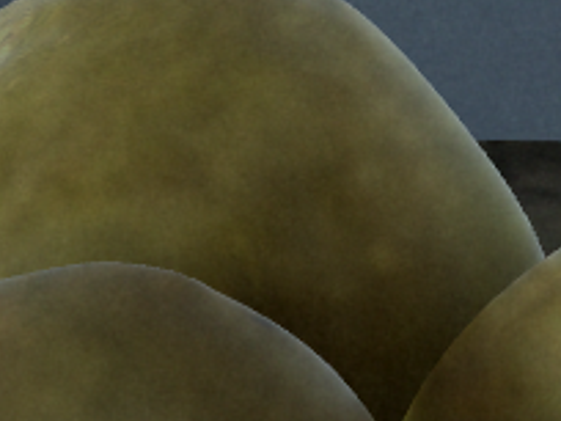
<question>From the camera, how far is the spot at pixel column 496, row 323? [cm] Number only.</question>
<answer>38.2</answer>
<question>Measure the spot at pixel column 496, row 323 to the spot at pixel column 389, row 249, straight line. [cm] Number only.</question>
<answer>2.0</answer>
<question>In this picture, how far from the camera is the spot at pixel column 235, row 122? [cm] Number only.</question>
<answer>39.9</answer>
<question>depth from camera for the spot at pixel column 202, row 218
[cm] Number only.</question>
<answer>39.3</answer>
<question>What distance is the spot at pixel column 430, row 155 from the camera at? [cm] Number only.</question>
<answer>40.8</answer>
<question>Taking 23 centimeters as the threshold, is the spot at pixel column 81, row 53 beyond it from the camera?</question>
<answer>yep</answer>
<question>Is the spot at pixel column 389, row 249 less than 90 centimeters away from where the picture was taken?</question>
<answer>yep</answer>
